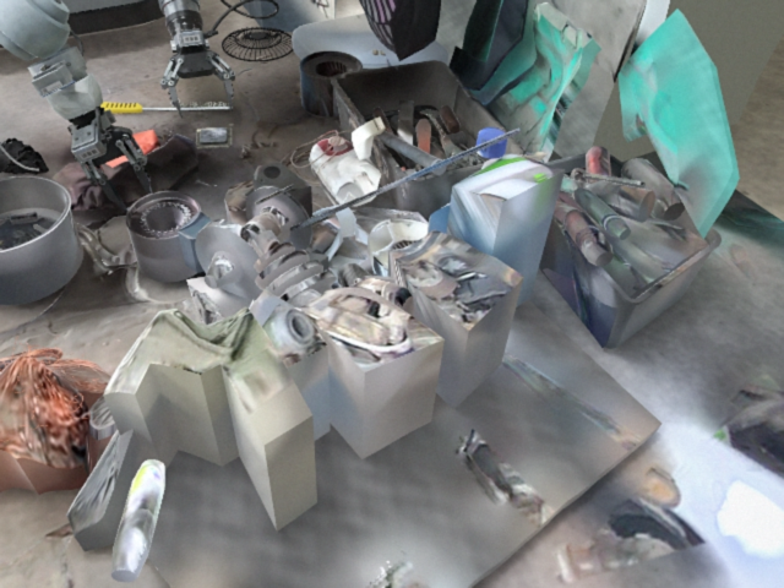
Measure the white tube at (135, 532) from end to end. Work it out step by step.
Real size ≈ 11.3 cm
Edge pixels: (121, 581), (156, 460)
Size in pixels = √((156 − 121)² + (581 − 460)²) = 126 px
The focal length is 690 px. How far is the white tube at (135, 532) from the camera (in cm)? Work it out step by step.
Distance from the camera = focal length × real size ÷ size in pixels = 690 × 11.3 ÷ 126 = 61.9 cm
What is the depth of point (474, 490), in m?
0.774
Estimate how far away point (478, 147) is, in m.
0.908
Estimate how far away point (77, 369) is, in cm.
85.4
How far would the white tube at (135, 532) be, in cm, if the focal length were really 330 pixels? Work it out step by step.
Distance from the camera = focal length × real size ÷ size in pixels = 330 × 11.3 ÷ 126 = 29.6 cm
